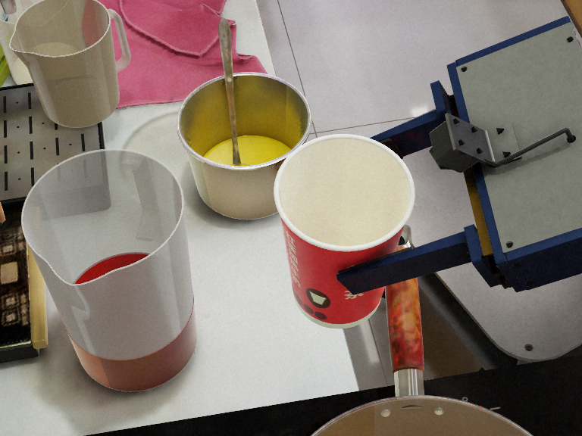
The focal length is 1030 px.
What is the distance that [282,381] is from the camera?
38.41 inches

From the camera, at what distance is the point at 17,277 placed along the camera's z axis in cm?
102.2

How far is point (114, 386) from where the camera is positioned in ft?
3.16

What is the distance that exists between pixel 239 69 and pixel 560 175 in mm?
700

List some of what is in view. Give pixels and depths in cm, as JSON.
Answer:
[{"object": "red paper cup", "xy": [348, 175], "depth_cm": 70.6}, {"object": "translucent jug", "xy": [64, 43], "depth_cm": 115.2}, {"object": "small ladle", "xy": [227, 54], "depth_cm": 108.9}]

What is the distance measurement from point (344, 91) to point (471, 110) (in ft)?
5.83

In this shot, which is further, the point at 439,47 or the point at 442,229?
the point at 439,47

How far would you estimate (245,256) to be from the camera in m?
1.07

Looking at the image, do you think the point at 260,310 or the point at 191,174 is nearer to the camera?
the point at 260,310

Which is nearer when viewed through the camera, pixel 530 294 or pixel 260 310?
pixel 260 310

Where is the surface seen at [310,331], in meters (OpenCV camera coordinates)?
(0.019, 0.112, 1.010)

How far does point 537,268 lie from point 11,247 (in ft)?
2.02

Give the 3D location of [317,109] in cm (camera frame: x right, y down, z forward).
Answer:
(6.2, -25.1, 237.9)

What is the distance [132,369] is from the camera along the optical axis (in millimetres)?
935

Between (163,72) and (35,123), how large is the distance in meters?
0.18

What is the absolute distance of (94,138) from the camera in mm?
1130

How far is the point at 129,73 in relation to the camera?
1.25 meters

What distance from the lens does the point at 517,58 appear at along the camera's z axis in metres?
0.65
